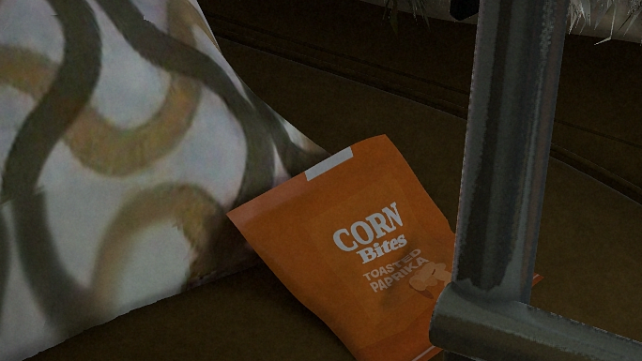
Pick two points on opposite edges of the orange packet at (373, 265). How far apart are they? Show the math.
Real size ≈ 12.7 cm
Edges: (304, 171), (438, 353)
Apparent size = √((438 − 304)² + (353 − 171)²) = 226 px
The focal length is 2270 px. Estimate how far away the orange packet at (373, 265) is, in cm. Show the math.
Depth = focal length × real size ÷ apparent size = 2270 × 12.7 ÷ 226 = 127.6 cm
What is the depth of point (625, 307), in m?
1.292
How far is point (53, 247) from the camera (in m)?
1.177
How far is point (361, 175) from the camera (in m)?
1.279
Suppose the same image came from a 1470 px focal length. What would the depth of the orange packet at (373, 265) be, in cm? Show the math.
Depth = focal length × real size ÷ apparent size = 1470 × 12.7 ÷ 226 = 82.6 cm
